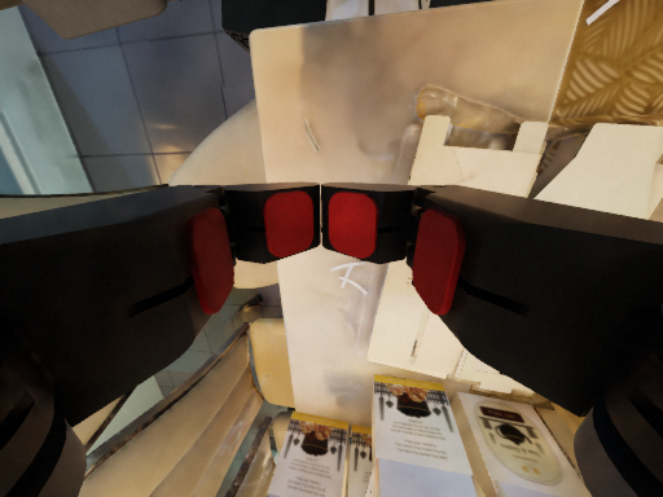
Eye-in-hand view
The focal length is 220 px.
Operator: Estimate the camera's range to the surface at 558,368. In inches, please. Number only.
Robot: 2.0
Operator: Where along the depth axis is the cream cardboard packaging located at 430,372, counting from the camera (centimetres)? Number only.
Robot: 28.6
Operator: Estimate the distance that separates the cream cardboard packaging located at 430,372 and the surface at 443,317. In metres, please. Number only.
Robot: 0.266
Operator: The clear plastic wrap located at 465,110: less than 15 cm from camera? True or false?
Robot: False.
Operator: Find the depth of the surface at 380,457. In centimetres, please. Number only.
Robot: 24.6
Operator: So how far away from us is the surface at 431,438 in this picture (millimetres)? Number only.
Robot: 264
